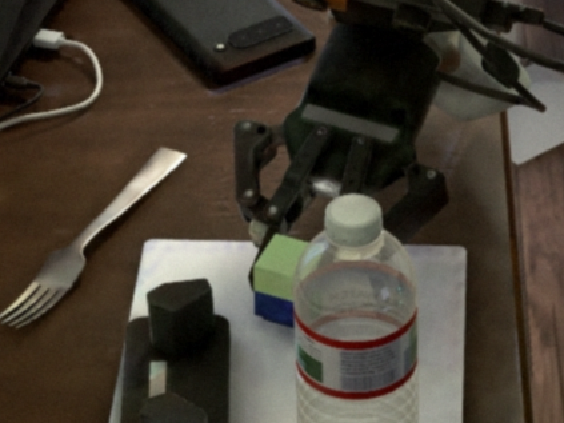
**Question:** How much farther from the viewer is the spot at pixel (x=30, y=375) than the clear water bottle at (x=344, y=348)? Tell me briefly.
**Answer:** Estimated 0.20 m.

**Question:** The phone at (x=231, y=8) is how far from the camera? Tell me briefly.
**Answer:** 1.59 m or so.

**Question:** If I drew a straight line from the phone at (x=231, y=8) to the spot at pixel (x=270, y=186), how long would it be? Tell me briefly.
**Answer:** Roughly 0.19 m.

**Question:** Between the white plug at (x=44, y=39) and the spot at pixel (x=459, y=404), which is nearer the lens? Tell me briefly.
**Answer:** Looks like the spot at pixel (x=459, y=404).

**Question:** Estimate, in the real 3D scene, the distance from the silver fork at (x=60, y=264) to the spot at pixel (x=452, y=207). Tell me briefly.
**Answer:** Approximately 0.25 m.

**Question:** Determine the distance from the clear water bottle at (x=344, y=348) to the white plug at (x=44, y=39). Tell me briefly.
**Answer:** About 0.52 m apart.

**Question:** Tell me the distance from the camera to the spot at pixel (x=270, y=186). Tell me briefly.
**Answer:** Roughly 1.46 m from the viewpoint.

